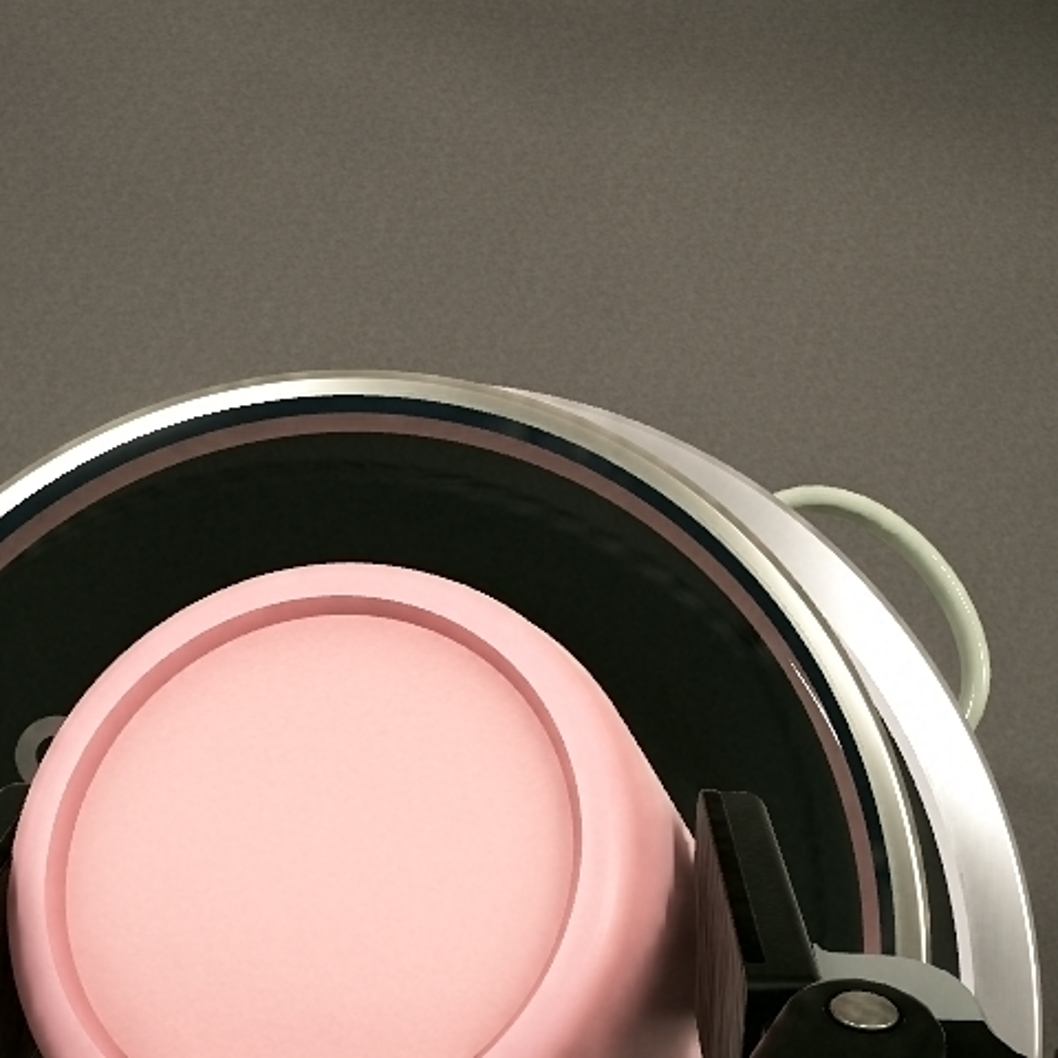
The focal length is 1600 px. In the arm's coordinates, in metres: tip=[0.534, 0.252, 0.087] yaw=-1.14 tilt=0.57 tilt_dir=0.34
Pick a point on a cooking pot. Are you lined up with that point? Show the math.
Cooking pot: pixel (893, 536)
Going straight down, the gripper lands at: (397, 913)
Gap right in the image ~ 0.108 m
Gap up in the image ~ 0.094 m
Image right, in the arm's axes = (cos(yaw), sin(yaw)) = (cos(-1.14), sin(-1.14)) = (0.418, -0.909)
Image up, in the arm's axes = (-sin(yaw), cos(yaw)) = (0.909, 0.418)
Move = gap right * image right + gap up * image up = 0.108 * (0.418, -0.909) + 0.094 * (0.909, 0.418) = (0.131, -0.059) m
Goal = tip + move = (0.534, 0.252) + (0.131, -0.059) = (0.665, 0.193) m
Distance to move = sqrt(0.131**2 + (-0.059)**2) = 0.144 m
Lined up (within 0.02 m)? 0.144 >= 0.02, so no
